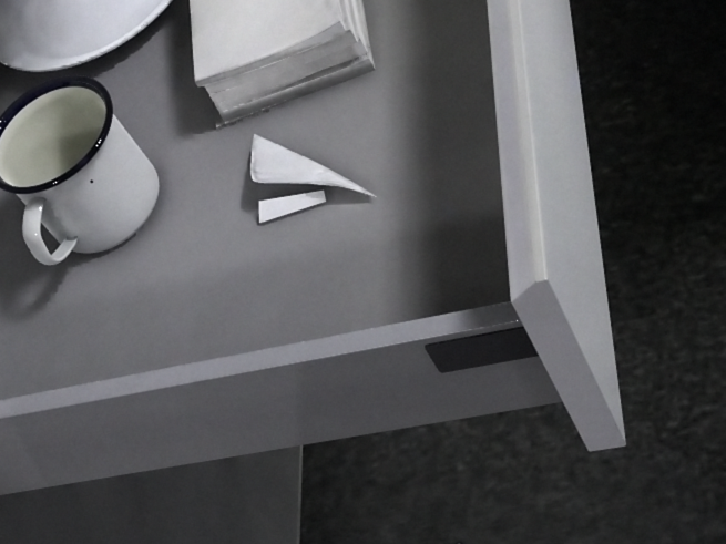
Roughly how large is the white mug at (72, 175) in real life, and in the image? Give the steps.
Real size ≈ 11.6 cm
Opposite edges: (25, 92), (113, 247)
Size in pixels = √((113 − 25)² + (247 − 92)²) = 178 px
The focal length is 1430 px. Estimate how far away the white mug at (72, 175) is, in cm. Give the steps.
Distance = focal length × real size / size in pixels = 1430 × 11.6 / 178 = 93.2 cm
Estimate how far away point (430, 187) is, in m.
0.850
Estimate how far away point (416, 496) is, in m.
1.535
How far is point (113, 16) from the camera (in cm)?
107.1
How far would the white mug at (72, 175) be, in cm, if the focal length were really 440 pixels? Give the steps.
Distance = focal length × real size / size in pixels = 440 × 11.6 / 178 = 28.7 cm
